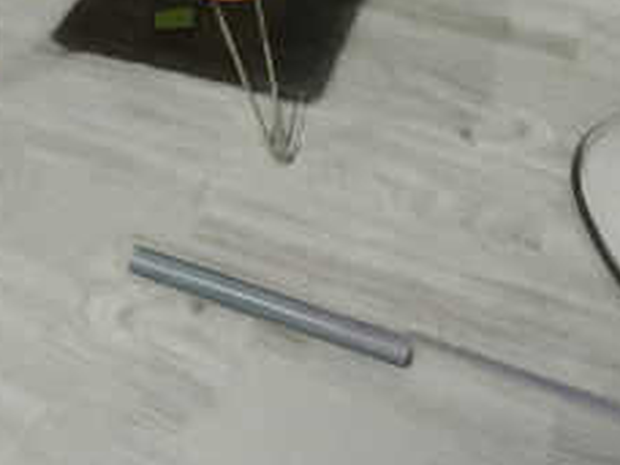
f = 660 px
Quick one: depth of the gray pipe @ 365,343 in cm?

71.7 cm

Which is farther away in this picture, the spot at pixel 295,330 or the spot at pixel 175,20?

the spot at pixel 175,20

What distance separates the spot at pixel 248,303 from the camera in cm?

73.3 cm

Can you measure the gray pipe @ 365,343 to the spot at pixel 248,303 in cm?

13.2 cm

Calculate the distance from the spot at pixel 175,20 to the spot at pixel 602,161. I need it in cm.

60.8 cm

How far is the spot at pixel 602,161 from me, looking through this camera in cm?

81.9 cm

How far off is the spot at pixel 605,235 from the spot at pixel 295,330 in cm?

38.4 cm

